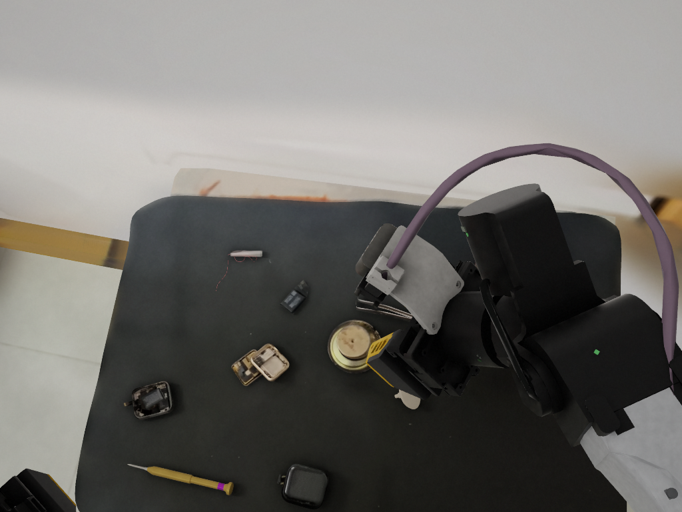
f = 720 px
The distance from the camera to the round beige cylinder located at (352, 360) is 33.2 inches.
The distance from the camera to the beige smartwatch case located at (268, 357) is 33.9 inches.
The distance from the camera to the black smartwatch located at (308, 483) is 31.2 inches.
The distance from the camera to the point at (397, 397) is 32.9 inches.
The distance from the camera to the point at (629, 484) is 15.1 inches.
